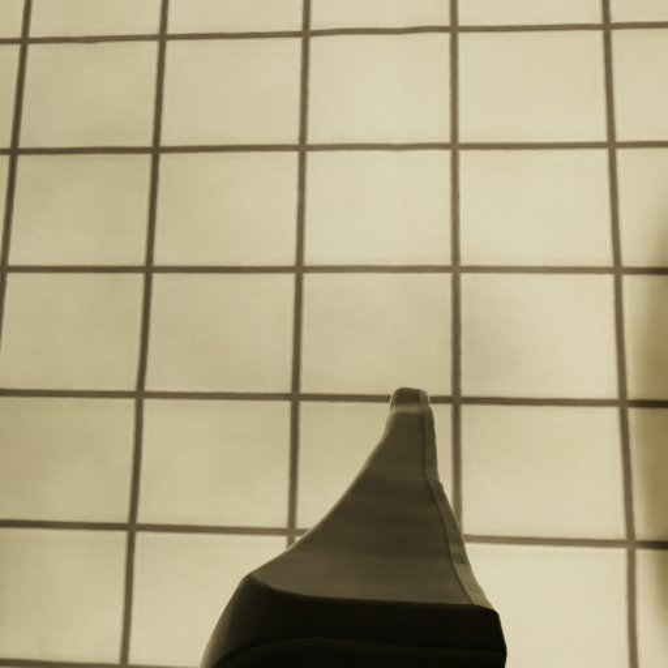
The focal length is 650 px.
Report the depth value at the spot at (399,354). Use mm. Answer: 194mm
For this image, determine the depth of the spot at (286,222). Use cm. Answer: 20cm
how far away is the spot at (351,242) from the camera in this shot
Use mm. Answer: 200mm
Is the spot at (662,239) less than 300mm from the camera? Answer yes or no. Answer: yes
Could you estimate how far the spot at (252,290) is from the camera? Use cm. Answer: 20cm
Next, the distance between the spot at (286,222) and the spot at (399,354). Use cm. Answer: 5cm
